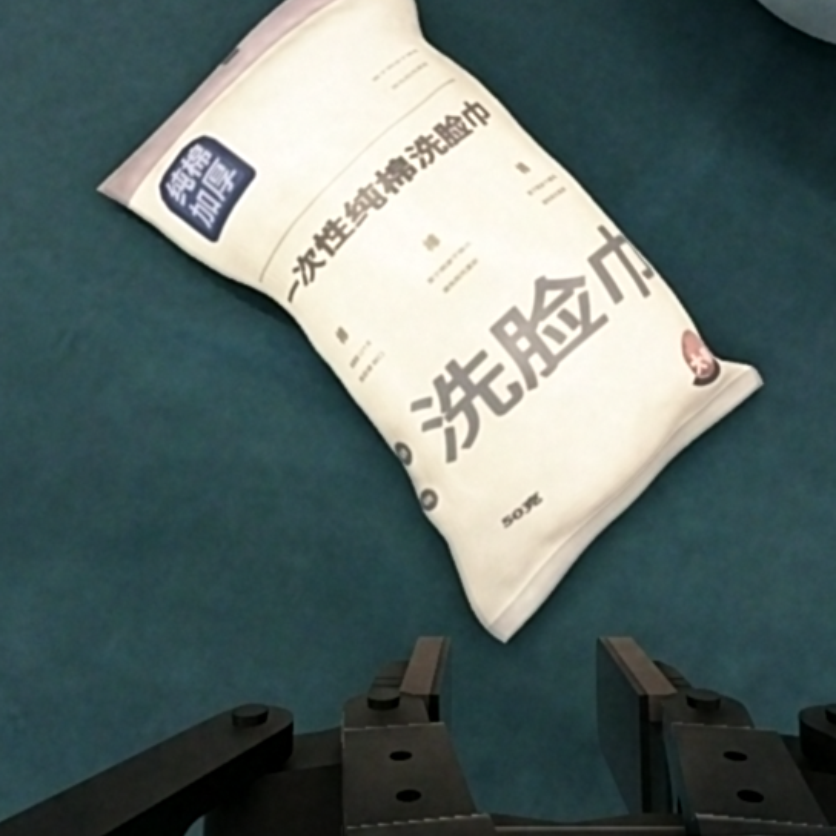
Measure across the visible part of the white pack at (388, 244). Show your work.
Real size ≈ 18.8 cm
Edges: (222, 62), (628, 506)
Size in pixels = sqrt((628 - 222)^2 + (506 - 62)^2) = 602 px
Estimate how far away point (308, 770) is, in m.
0.10
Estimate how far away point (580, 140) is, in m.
0.25
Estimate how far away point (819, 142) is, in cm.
24.6
